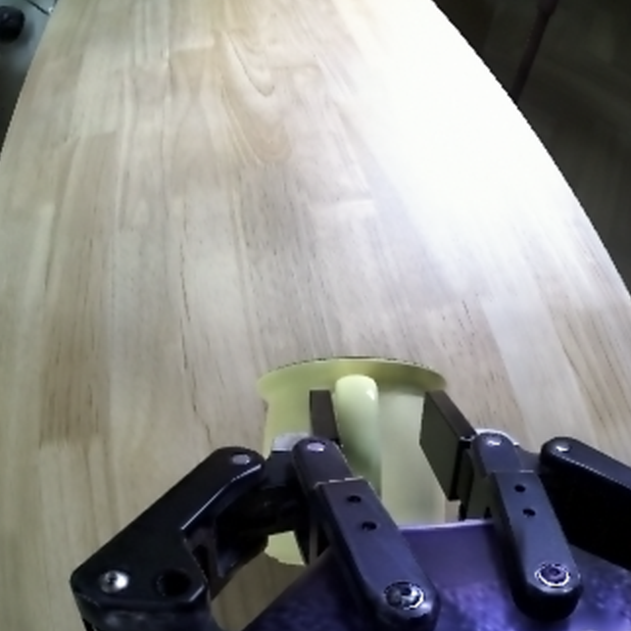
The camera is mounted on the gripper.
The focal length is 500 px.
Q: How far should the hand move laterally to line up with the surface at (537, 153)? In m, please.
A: 0.200 right
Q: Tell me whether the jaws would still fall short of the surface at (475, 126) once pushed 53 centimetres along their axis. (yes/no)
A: no
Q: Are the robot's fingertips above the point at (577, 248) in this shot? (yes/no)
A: no
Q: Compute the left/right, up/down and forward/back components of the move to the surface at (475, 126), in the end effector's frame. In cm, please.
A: 14.4 right, 14.2 up and 29.9 forward
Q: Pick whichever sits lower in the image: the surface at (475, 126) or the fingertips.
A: the fingertips
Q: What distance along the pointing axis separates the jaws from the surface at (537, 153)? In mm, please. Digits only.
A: 279
